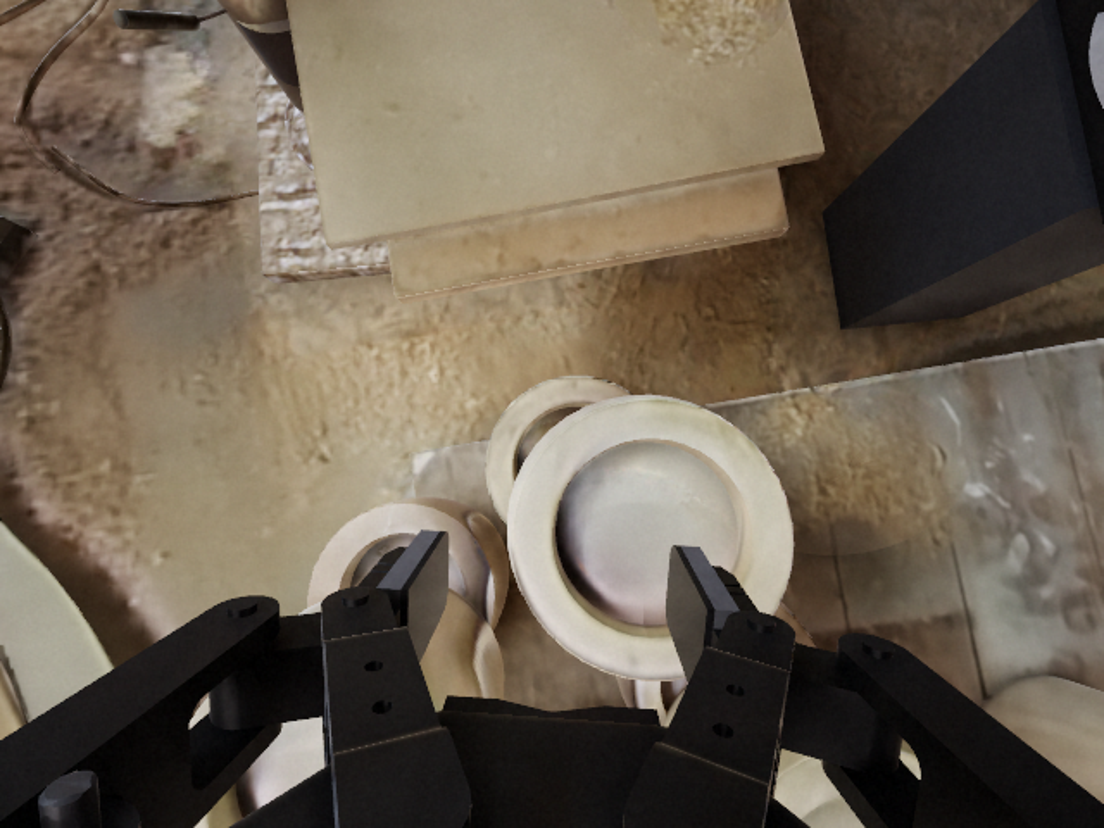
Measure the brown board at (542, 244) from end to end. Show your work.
Real span ≈ 25.3 cm
Edges: (391, 272), (784, 201)
Span in pixels = √((784 − 391)² + (272 − 201)²) = 399 px
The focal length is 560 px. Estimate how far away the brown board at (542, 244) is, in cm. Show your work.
Distance = focal length × real span ÷ span in pixels = 560 × 25.3 ÷ 399 = 35.5 cm
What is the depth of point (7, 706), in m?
0.572
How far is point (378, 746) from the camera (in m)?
0.060
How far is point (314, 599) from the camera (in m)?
0.372
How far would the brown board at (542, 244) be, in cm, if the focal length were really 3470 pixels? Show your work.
Distance = focal length × real span ÷ span in pixels = 3470 × 25.3 ÷ 399 = 220.0 cm
